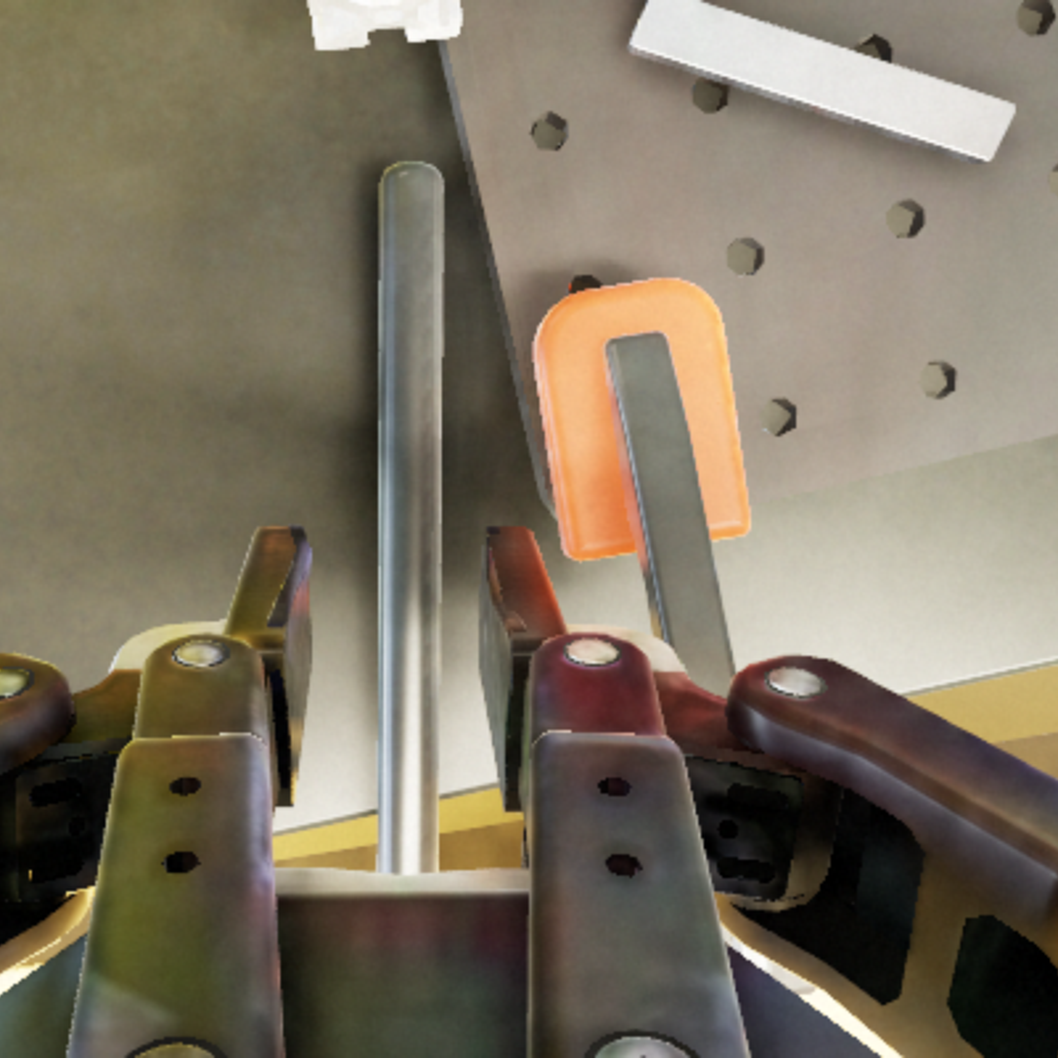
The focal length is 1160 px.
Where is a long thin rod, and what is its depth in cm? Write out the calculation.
Pixel: (398, 461)
Endpoints: (378, 518), (441, 518)
Size in pixels = 441 - 378 = 63 px
True size: about 1.0 cm
Distance = focal length * true size / size in pixels = 1160 * 1.0 / 63 = 18.4 cm
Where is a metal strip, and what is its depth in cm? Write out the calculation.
Pixel: (723, 43)
Endpoints: (640, 19), (1002, 136)
Size in pixels = sqrt((1002 - 640)^2 + (136 - 19)^2) = 380 px
True size: about 5.7 cm
Distance = focal length * true size / size in pixels = 1160 * 5.7 / 380 = 17.4 cm
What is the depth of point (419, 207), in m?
0.18
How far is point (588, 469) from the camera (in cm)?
16.5
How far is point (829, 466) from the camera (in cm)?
18.1
